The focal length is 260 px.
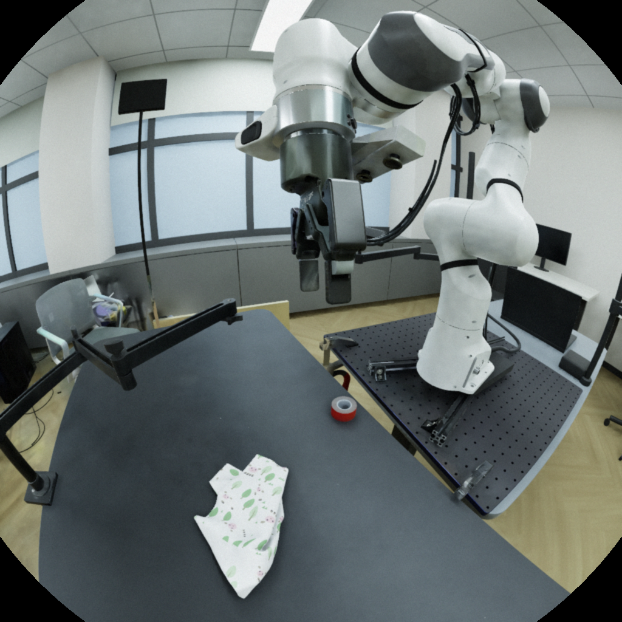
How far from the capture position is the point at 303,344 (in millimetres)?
2170

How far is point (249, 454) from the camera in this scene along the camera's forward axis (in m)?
0.41

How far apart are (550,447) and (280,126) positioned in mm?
751

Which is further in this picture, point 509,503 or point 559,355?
point 559,355

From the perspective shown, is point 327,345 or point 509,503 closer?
point 509,503

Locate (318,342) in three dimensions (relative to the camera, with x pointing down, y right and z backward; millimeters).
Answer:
(262, 64, -2209)

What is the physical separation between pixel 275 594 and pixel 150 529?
0.20 metres

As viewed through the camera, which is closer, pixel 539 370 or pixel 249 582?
pixel 249 582

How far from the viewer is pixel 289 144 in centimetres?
21.6

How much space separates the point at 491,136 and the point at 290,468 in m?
0.77

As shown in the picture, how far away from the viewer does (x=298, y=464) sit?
0.40 m

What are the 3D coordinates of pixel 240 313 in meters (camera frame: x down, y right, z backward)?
(0.008, -0.264, -0.965)

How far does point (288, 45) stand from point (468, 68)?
214 millimetres

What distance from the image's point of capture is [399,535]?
268 mm

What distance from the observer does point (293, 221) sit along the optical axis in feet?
1.00

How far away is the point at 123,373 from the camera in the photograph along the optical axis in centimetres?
29.0

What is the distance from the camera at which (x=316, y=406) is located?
0.54 m
